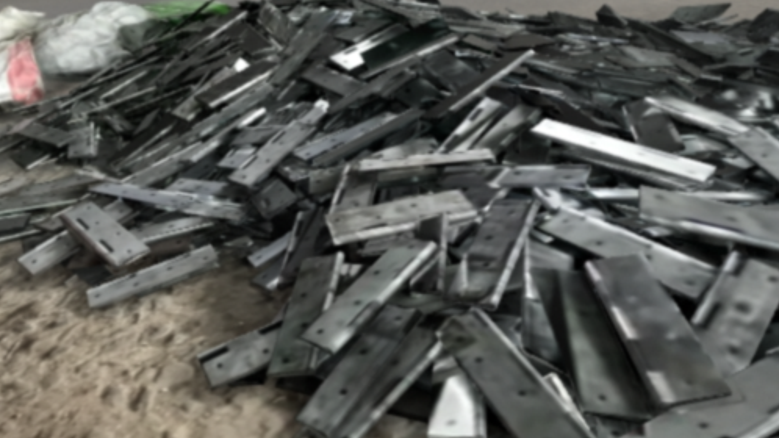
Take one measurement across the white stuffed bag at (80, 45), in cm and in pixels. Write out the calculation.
Actual size ≈ 25.6 cm
Endpoints: (31, 60), (159, 22)
Apparent size = √((159 - 31)² + (60 - 22)²) = 134 px
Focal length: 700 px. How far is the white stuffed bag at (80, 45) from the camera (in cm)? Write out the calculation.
Depth = focal length × actual size / apparent size = 700 × 25.6 / 134 = 133.7 cm
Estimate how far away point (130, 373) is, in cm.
53.2
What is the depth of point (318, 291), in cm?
53.4
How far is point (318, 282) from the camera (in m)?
0.544
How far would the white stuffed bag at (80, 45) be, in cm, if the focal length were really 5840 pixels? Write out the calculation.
Depth = focal length × actual size / apparent size = 5840 × 25.6 / 134 = 1115.7 cm
